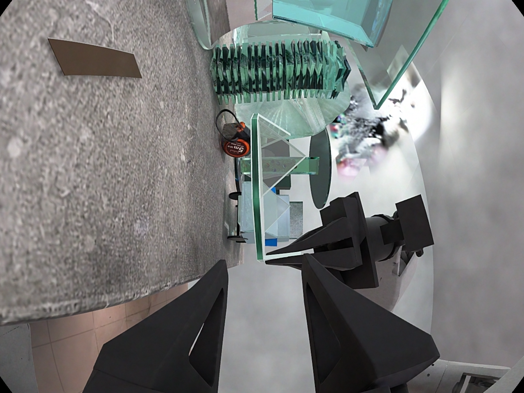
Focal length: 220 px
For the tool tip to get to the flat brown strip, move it 8.8 cm to the left, 10.9 cm up and 2.8 cm forward.
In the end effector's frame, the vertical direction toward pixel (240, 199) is down.
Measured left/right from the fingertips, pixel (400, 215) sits 11.2 cm to the right.
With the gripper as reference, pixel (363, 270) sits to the right.
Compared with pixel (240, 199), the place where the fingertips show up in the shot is lower.
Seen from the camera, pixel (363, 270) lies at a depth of 20.1 cm.
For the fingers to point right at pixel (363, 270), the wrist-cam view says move down.
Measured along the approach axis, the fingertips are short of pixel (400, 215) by 4.9 cm.
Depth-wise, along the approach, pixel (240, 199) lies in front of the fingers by 33.4 cm.
